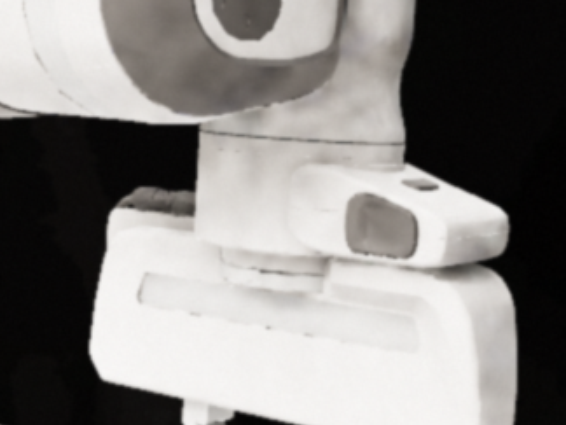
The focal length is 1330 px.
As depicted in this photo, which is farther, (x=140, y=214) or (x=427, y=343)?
(x=140, y=214)

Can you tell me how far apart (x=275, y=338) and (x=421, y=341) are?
69 millimetres

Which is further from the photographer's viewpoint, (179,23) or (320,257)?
(320,257)

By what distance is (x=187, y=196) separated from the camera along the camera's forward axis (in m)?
0.602

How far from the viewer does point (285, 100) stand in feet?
1.668

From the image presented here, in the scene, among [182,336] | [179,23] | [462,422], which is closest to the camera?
[179,23]

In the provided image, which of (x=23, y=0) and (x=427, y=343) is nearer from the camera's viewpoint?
(x=23, y=0)

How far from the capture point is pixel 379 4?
1.749 ft

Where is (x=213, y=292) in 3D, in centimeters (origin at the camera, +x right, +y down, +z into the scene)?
(-3.0, 3.5, 58.3)

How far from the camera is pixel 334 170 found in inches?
20.66

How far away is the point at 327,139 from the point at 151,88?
0.302ft

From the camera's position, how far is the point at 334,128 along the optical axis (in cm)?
53.1

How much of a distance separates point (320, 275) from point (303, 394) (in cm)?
5.1

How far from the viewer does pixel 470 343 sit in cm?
51.0

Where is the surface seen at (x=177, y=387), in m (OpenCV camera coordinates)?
(-0.047, 0.078, 0.593)

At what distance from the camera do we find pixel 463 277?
20.73 inches

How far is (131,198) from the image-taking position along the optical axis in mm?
619

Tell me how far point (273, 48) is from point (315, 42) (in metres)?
0.022

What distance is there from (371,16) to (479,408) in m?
0.159

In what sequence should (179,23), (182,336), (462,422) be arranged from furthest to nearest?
(182,336), (462,422), (179,23)

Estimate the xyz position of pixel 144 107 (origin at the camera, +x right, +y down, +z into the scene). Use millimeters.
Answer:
(-50, -38, 476)

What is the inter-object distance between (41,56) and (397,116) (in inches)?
6.05

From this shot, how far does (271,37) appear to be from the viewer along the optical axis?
1.564 ft
